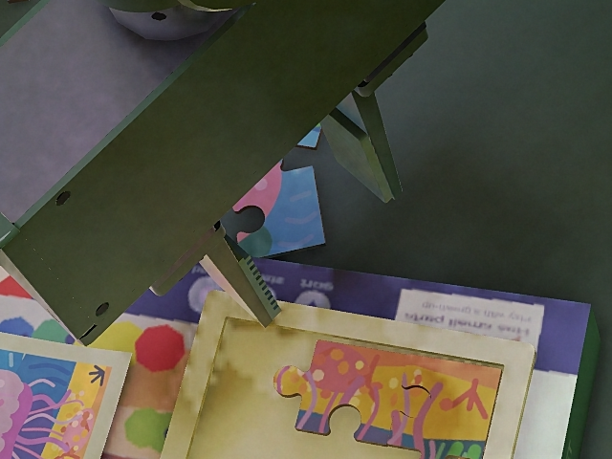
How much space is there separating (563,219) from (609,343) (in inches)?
1.86

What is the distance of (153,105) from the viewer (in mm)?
534

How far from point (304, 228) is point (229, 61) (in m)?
0.22

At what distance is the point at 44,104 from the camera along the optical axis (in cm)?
53.8

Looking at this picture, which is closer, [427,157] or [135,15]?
[135,15]

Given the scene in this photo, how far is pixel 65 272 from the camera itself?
1.819 ft

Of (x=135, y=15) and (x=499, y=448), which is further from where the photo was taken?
(x=499, y=448)

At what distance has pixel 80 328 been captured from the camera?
22.78 inches

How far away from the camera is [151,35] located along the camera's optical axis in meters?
0.54

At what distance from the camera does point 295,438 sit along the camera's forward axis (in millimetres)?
696

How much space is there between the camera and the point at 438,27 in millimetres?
787

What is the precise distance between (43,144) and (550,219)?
0.26 meters

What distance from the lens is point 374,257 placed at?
757 mm

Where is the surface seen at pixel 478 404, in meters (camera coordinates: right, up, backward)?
(0.053, -0.054, -0.686)

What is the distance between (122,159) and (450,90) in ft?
0.84

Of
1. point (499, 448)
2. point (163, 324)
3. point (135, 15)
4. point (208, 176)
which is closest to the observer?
point (135, 15)

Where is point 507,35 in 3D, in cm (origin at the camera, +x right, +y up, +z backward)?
(7.0, 6.8, -78.0)

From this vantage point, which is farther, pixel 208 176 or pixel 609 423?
pixel 609 423

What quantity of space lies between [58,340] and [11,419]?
0.098 ft

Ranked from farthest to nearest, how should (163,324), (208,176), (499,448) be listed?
(163,324) > (499,448) > (208,176)

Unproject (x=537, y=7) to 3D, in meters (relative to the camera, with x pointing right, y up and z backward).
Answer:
(0.081, 0.078, -0.783)

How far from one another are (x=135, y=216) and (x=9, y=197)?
0.04 metres

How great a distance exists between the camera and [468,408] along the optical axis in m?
0.69
